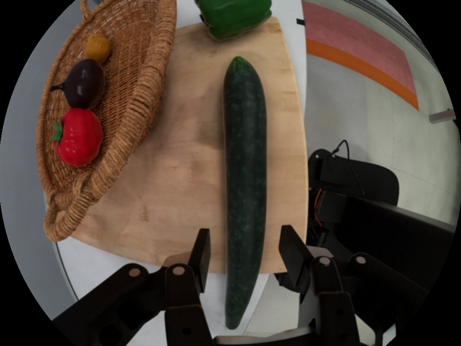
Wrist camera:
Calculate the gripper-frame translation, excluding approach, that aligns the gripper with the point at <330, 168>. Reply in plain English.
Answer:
About 28.7 cm to the right and 0.4 cm up.
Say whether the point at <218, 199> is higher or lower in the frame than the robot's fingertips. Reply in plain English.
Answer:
The point at <218, 199> is higher in the frame.
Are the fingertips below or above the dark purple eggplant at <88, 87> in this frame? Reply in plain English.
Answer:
The fingertips appear below the dark purple eggplant at <88, 87> in the frame.
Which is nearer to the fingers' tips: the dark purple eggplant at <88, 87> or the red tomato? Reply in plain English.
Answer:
The red tomato, it's closer.
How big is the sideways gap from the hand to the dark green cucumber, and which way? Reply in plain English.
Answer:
Something like 0.7 cm to the right.
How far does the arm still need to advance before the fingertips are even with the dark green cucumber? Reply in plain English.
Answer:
2.9 cm in the pointing direction.
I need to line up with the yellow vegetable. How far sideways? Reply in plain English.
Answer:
Roughly 22.0 cm to the left for the yellow vegetable.
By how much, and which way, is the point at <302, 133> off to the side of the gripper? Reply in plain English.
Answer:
Looks like 6.7 cm to the right.
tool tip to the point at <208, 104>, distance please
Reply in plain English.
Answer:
14.2 cm away.
